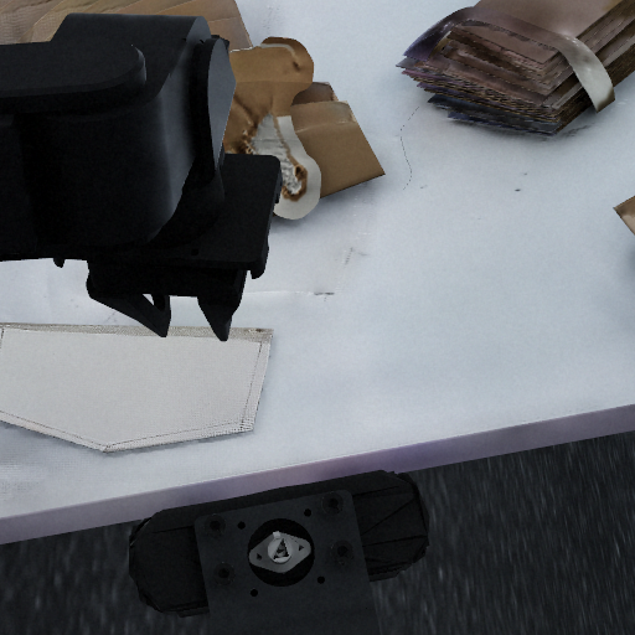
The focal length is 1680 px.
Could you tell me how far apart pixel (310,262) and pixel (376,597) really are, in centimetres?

92.3 cm

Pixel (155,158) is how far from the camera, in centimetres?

66.1 cm

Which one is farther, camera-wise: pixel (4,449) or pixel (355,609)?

Pixel (4,449)

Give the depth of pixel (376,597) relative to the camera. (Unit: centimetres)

185.8 cm

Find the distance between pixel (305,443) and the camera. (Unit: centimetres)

91.4 cm

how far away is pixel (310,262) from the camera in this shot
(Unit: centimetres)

100.3 cm

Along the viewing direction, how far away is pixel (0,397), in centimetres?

94.7 cm

